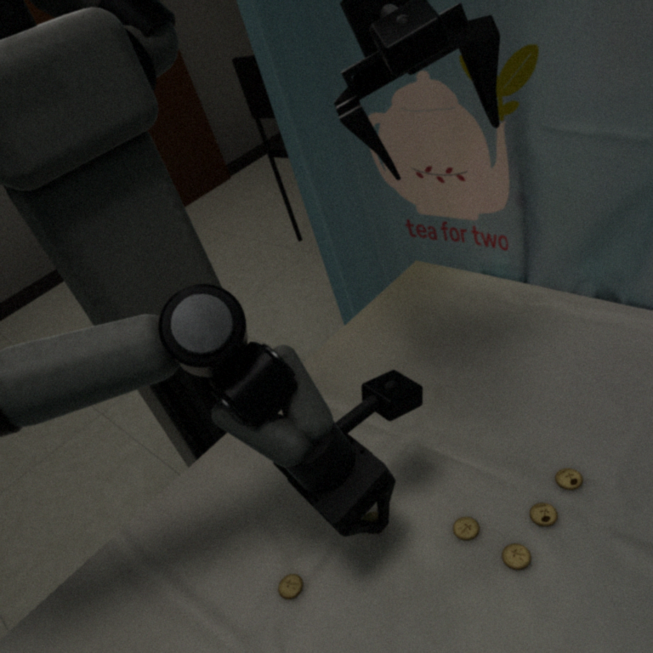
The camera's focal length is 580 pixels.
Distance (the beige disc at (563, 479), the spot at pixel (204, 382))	62cm
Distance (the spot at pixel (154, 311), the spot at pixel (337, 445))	38cm
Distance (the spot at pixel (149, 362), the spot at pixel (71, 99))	34cm
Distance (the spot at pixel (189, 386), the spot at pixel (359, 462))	53cm
